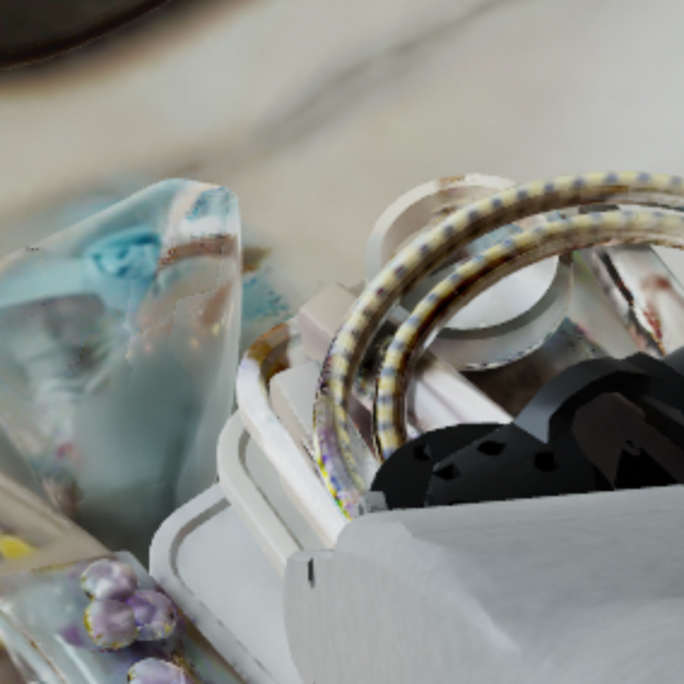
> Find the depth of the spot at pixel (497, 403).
Somewhere near 1.66 metres.
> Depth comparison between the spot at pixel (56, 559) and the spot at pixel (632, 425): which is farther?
It would be the spot at pixel (56, 559).
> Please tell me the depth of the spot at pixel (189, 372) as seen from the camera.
Approximately 1.77 metres.
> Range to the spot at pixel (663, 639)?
1.22 metres.
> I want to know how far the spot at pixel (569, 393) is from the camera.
I'd say 1.42 metres.
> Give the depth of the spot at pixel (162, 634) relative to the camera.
Looks like 1.72 metres.
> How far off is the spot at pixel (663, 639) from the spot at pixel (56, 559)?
Roughly 0.55 metres.
